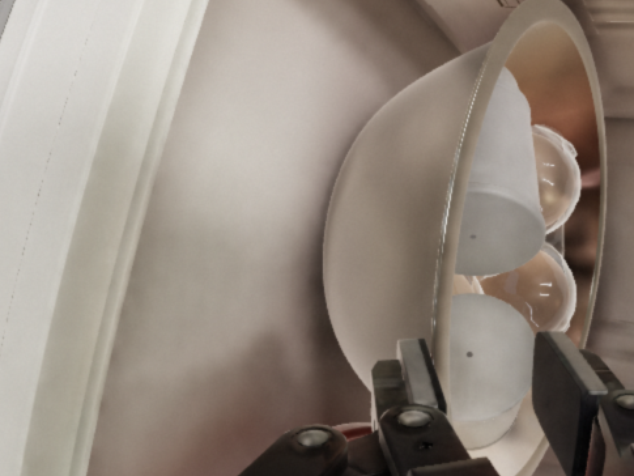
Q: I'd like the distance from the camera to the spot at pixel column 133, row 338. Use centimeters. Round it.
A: 18 centimeters.
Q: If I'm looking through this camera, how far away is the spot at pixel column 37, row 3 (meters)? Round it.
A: 0.16 meters.
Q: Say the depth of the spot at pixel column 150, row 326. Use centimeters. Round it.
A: 19 centimeters.
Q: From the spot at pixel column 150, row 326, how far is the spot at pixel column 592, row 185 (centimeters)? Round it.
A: 22 centimeters.
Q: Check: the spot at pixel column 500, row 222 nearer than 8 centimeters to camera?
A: No.
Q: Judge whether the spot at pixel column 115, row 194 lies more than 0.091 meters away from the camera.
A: Yes.
